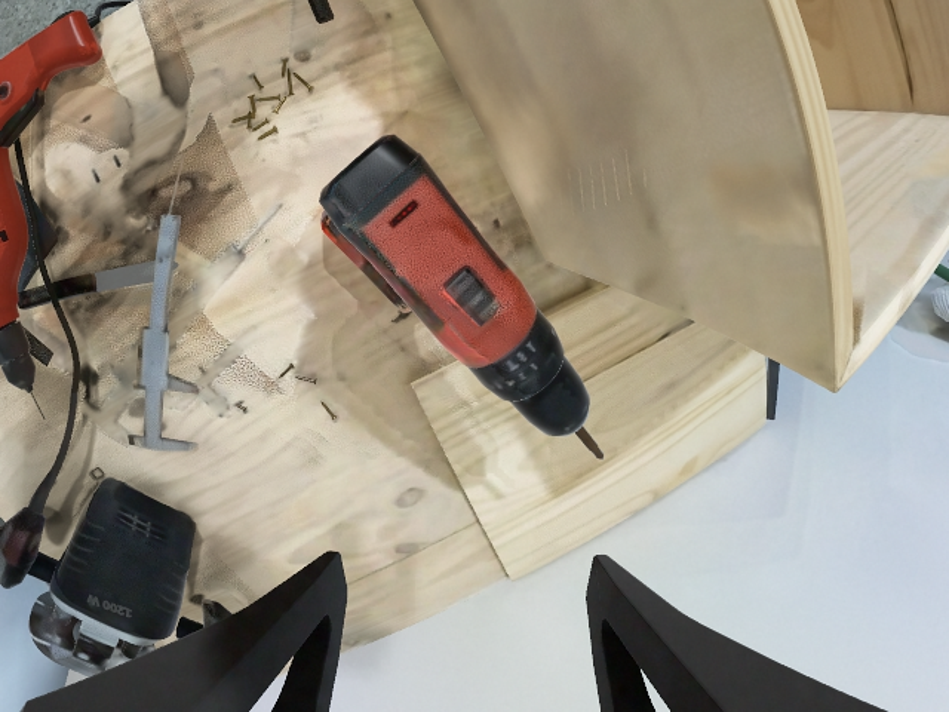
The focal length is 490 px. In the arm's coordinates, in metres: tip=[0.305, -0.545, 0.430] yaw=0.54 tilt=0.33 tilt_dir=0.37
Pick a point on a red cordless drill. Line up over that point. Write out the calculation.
Red cordless drill: at (405, 224)
Spot straight below the gripper: (344, 266)
Gap right in the image ~ 0.016 m
Gap up in the image ~ 0.059 m
Image right, in the arm's axes = (cos(yaw), sin(yaw)) = (cos(0.54), sin(0.54)) = (0.858, 0.514)
Image up, in the arm's axes = (-sin(yaw), cos(yaw)) = (-0.514, 0.858)
Move = gap right * image right + gap up * image up = 0.016 * (0.858, 0.514) + 0.059 * (-0.514, 0.858) = (-0.017, 0.059) m
Goal = tip + move = (0.305, -0.545) + (-0.017, 0.059) = (0.288, -0.486) m
Length of the move = sqrt((-0.017)**2 + 0.059**2) = 0.061 m
Lined up already (within 0.02 m)? 0.061 >= 0.02, so no
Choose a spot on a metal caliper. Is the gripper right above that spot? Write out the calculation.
Metal caliper: at (156, 371)
Spot straight below the gripper: (344, 266)
Gap right in the image ~ -0.190 m
Gap up in the image ~ -0.078 m
Image right, in the arm's axes = (cos(yaw), sin(yaw)) = (cos(0.54), sin(0.54)) = (0.858, 0.514)
Image up, in the arm's axes = (-sin(yaw), cos(yaw)) = (-0.514, 0.858)
Move = gap right * image right + gap up * image up = -0.190 * (0.858, 0.514) + (-0.078) * (-0.514, 0.858) = (-0.123, -0.165) m
Goal = tip + move = (0.305, -0.545) + (-0.123, -0.165) = (0.182, -0.710) m
Length of the move = sqrt((-0.123)**2 + (-0.165)**2) = 0.206 m
Lined up (within 0.02 m)? 0.206 >= 0.02, so no
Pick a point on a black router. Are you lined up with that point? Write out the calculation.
Black router: at (146, 545)
Spot straight below the gripper: (344, 266)
Gap right in the image ~ -0.229 m
Gap up in the image ~ -0.222 m
Image right, in the arm's axes = (cos(yaw), sin(yaw)) = (cos(0.54), sin(0.54)) = (0.858, 0.514)
Image up, in the arm's axes = (-sin(yaw), cos(yaw)) = (-0.514, 0.858)
Move = gap right * image right + gap up * image up = -0.229 * (0.858, 0.514) + (-0.222) * (-0.514, 0.858) = (-0.082, -0.308) m
Goal = tip + move = (0.305, -0.545) + (-0.082, -0.308) = (0.223, -0.853) m
Length of the move = sqrt((-0.082)**2 + (-0.308)**2) = 0.319 m
Lined up (within 0.02 m)? 0.319 >= 0.02, so no
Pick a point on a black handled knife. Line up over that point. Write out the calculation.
Black handled knife: at (119, 279)
Spot straight below the gripper: (344, 266)
Gap right in the image ~ -0.209 m
Gap up in the image ~ 0.012 m (measured parallel to the ground, though from here the point appears below the landing spot)
Image right, in the arm's axes = (cos(yaw), sin(yaw)) = (cos(0.54), sin(0.54)) = (0.858, 0.514)
Image up, in the arm's axes = (-sin(yaw), cos(yaw)) = (-0.514, 0.858)
Move = gap right * image right + gap up * image up = -0.209 * (0.858, 0.514) + 0.012 * (-0.514, 0.858) = (-0.185, -0.097) m
Goal = tip + move = (0.305, -0.545) + (-0.185, -0.097) = (0.120, -0.642) m
Length of the move = sqrt((-0.185)**2 + (-0.097)**2) = 0.209 m
Lined up already (within 0.02 m)? 0.209 >= 0.02, so no
